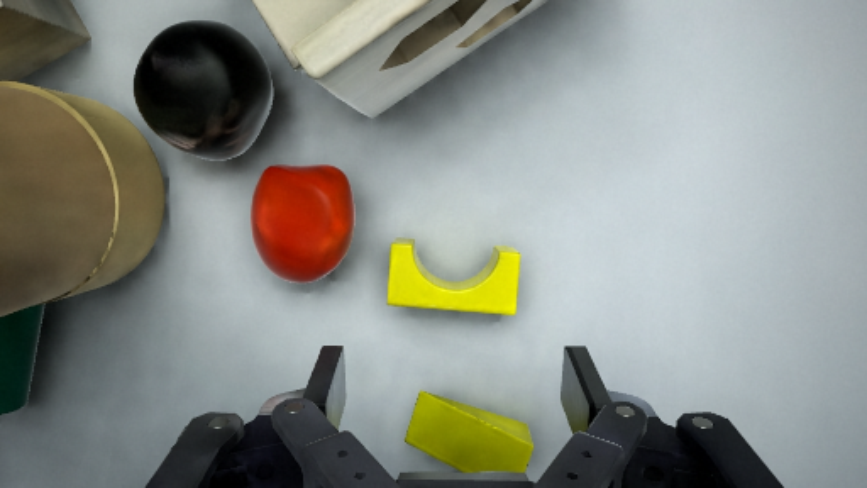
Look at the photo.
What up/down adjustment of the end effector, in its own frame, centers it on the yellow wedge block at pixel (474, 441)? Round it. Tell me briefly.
Shift 8 centimetres down.
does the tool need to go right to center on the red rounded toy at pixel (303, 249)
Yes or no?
no
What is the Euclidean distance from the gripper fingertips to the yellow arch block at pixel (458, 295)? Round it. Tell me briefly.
Looks like 7 centimetres.
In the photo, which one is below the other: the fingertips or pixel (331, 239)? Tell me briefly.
The fingertips appear below pixel (331, 239) in the photo.
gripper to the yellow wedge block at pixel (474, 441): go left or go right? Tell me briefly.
Right, judging by the image.
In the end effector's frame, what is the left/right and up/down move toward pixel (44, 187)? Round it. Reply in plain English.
Needs 14 centimetres to the left and 6 centimetres up to point at pixel (44, 187).
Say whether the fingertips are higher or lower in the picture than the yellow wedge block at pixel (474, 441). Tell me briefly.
In the picture, the fingertips appear higher than the yellow wedge block at pixel (474, 441).
